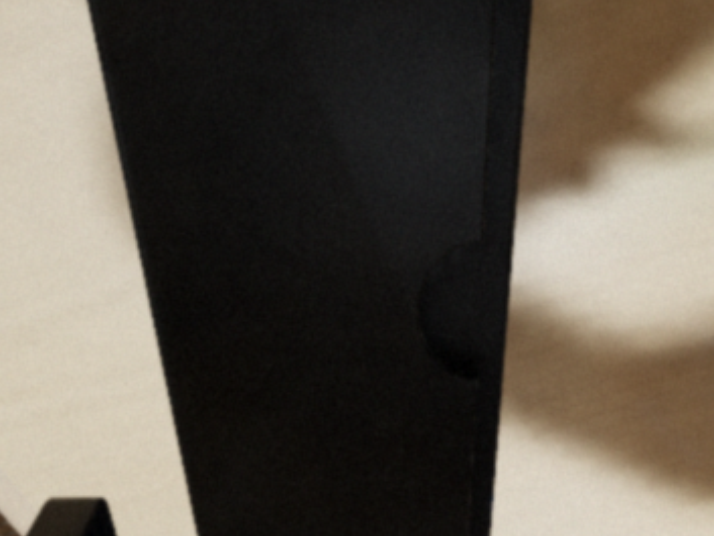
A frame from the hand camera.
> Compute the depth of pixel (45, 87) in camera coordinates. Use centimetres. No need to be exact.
24 cm
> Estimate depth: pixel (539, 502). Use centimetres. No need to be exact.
32 cm
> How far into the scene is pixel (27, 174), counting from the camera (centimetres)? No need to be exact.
25 cm
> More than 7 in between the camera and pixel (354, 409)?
no
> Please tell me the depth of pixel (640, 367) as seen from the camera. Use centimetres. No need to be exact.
28 cm
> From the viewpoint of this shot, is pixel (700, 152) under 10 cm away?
no
